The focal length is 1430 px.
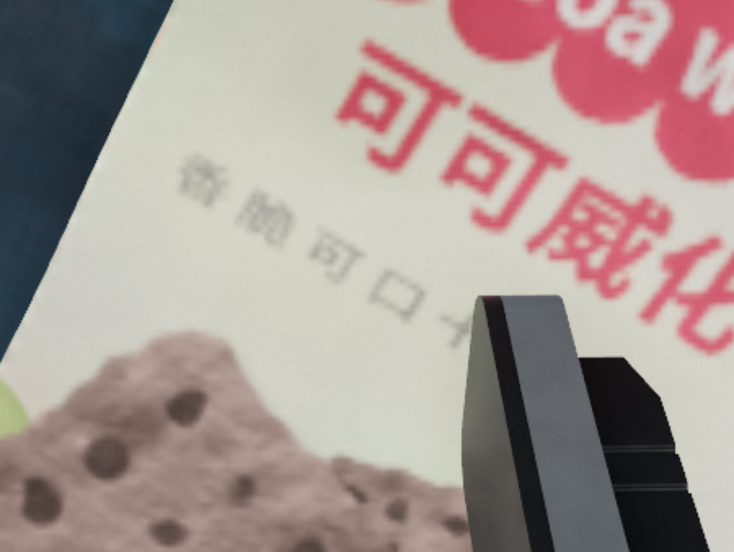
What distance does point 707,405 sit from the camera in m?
0.164

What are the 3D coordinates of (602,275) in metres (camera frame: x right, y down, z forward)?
(0.026, 0.000, 0.158)

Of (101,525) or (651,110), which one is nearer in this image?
(651,110)

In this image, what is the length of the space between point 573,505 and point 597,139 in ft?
0.200

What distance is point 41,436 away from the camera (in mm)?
174

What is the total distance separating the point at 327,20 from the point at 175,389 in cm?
4.8

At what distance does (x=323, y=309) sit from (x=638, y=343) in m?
0.035

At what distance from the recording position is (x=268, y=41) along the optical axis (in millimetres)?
153

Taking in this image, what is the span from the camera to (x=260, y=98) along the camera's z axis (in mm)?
155

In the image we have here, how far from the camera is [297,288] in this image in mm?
163

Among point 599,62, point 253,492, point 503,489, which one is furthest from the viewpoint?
point 253,492

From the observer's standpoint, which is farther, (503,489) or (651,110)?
(651,110)

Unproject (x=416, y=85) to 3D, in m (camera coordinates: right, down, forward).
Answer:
(0.005, -0.020, 0.152)

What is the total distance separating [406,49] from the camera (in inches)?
5.95

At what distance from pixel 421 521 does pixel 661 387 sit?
3.3cm

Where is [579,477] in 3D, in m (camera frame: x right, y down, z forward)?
(0.015, 0.014, 0.103)

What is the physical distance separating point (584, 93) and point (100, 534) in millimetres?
81

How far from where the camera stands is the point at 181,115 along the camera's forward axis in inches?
6.18

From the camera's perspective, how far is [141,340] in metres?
0.168

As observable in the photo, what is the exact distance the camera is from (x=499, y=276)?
16.0 cm

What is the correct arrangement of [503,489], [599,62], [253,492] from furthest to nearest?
1. [253,492]
2. [599,62]
3. [503,489]

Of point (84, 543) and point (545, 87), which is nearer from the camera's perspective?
point (545, 87)

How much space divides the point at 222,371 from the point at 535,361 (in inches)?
2.50
